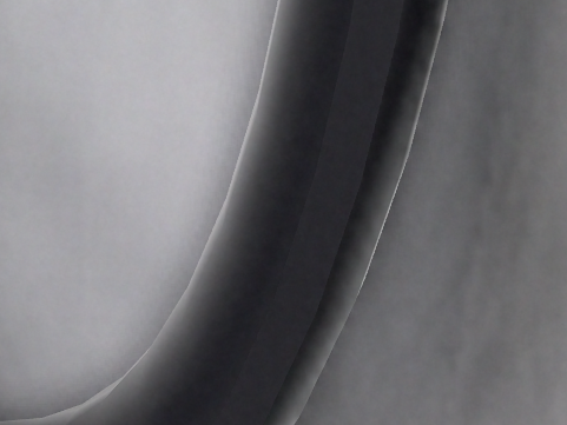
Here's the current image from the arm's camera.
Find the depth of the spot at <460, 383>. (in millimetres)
About 71 millimeters.

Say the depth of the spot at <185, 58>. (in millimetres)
About 64 millimeters.

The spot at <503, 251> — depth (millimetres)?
About 68 millimeters.

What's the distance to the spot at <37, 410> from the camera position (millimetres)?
About 72 millimeters.

